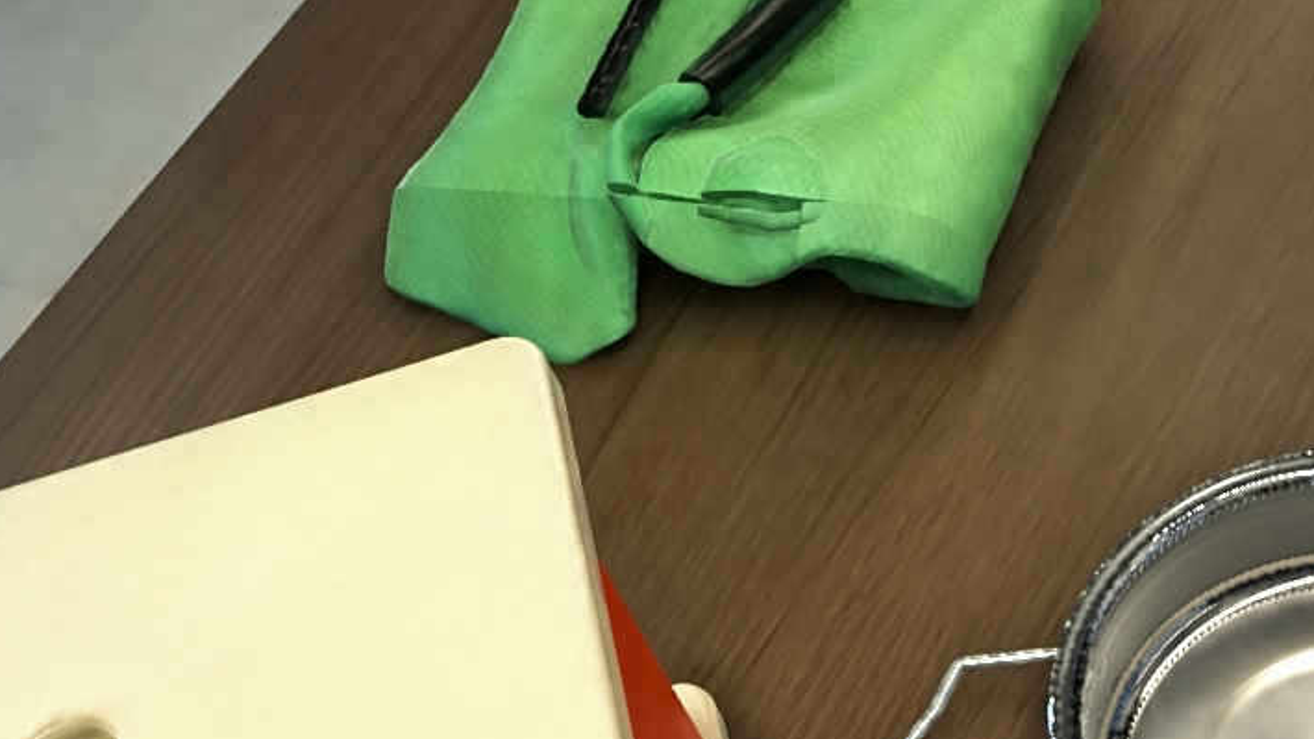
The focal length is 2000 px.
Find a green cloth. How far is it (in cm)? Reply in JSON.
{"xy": [580, 169], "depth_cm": 43.0}
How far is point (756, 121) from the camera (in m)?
0.428
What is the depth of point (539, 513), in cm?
27.4
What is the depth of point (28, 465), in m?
0.454
